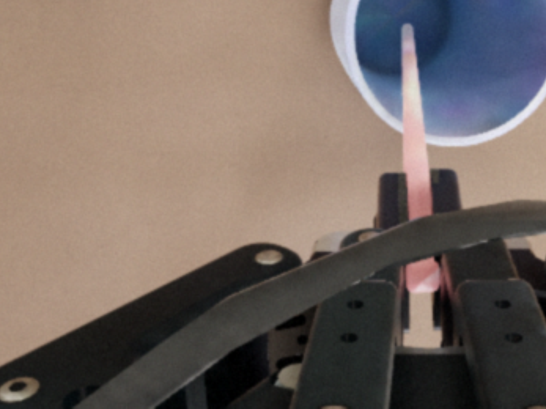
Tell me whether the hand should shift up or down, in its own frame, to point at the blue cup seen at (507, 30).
up
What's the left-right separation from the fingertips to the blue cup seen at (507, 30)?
right 4 cm
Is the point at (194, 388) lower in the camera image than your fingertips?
yes
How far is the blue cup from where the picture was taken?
34 cm
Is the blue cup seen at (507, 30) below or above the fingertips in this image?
above
